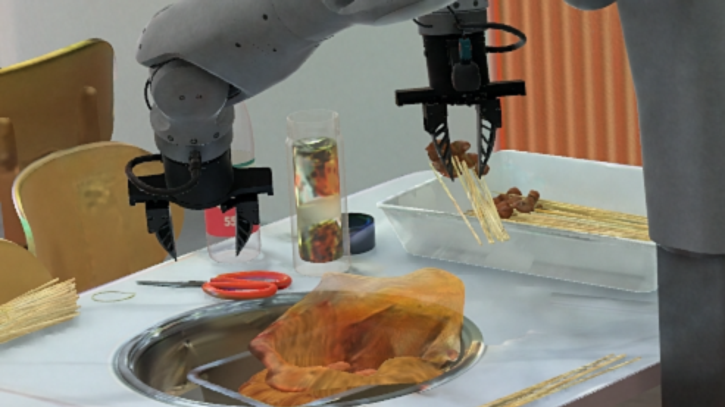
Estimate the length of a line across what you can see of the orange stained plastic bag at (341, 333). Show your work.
Actual size ≈ 23.9 cm
Opposite edges: (248, 350), (463, 312)
Apparent size = √((463 - 248)² + (350 - 312)²) = 218 px
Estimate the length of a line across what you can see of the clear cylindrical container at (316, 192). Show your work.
Actual size ≈ 6.6 cm
Opposite edges: (288, 194), (346, 190)
Apparent size = √((346 - 288)² + (194 - 190)²) = 58 px
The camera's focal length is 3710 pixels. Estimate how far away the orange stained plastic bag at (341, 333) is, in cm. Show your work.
Depth = focal length × actual size / apparent size = 3710 × 23.9 / 218 = 406.7 cm
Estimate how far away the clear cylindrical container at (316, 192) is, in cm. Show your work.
Depth = focal length × actual size / apparent size = 3710 × 6.6 / 58 = 422.2 cm
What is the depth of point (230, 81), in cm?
347.8
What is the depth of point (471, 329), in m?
4.016
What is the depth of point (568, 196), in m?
4.402
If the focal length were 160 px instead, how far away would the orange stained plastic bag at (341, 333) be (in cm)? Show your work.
Depth = focal length × actual size / apparent size = 160 × 23.9 / 218 = 17.5 cm
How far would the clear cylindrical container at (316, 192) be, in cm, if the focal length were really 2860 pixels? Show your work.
Depth = focal length × actual size / apparent size = 2860 × 6.6 / 58 = 325.4 cm
